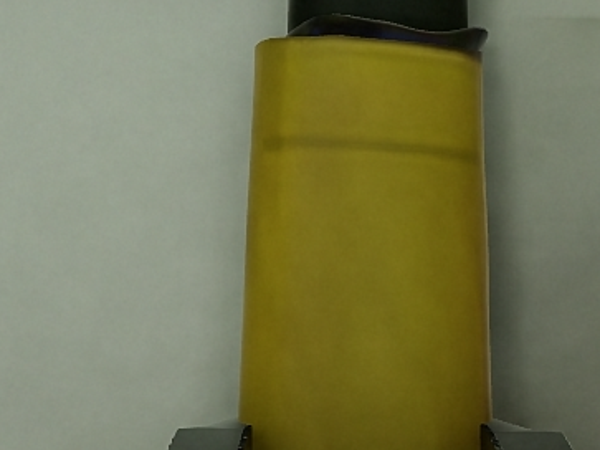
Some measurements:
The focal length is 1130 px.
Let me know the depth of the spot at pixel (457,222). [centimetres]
approx. 21 centimetres
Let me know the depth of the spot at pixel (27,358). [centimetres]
approx. 26 centimetres
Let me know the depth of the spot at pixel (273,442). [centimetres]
approx. 21 centimetres
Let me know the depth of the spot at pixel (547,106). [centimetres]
approx. 26 centimetres
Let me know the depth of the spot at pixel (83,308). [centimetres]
approx. 26 centimetres
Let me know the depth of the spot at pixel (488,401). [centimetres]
approx. 22 centimetres
